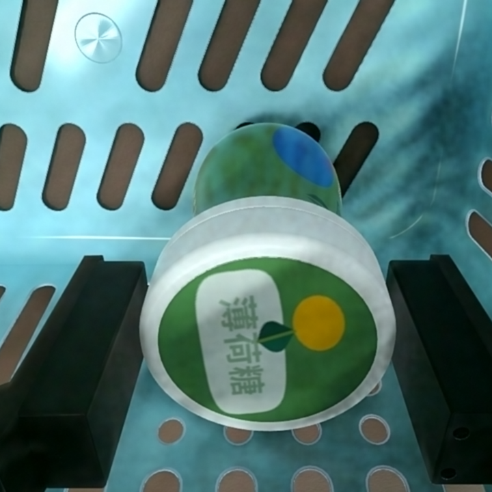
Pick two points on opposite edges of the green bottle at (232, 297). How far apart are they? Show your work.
Real size ≈ 5.1 cm
Endpoints: (140, 340), (362, 237)
Apparent size = sqrt((362 - 140)^2 + (340 - 237)^2) = 245 px
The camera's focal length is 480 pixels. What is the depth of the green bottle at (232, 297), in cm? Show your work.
Depth = focal length * real size / apparent size = 480 * 5.1 / 245 = 10.0 cm
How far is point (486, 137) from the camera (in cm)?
15.7
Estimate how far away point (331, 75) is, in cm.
17.0
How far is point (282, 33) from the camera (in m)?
0.163
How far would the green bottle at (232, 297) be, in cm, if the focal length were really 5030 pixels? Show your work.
Depth = focal length * real size / apparent size = 5030 * 5.1 / 245 = 104.7 cm
